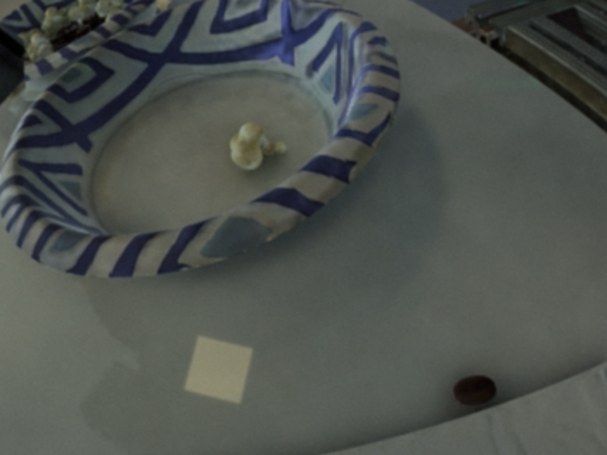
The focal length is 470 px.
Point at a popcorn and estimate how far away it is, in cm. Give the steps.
Pixel: (255, 144)
Endpoints: (242, 167), (264, 137)
Span in pixels = sqrt((264 - 242)**2 + (167 - 137)**2) = 37 px
Real span ~ 1.4 cm
Depth = focal length * real span / span in pixels = 470 * 1.4 / 37 = 17.8 cm
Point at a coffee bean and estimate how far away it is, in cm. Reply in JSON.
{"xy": [462, 388], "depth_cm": 10.5}
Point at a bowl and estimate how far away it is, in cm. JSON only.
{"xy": [165, 134], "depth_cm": 19.7}
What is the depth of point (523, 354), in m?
0.111
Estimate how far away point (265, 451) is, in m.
0.113
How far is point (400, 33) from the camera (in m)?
0.209
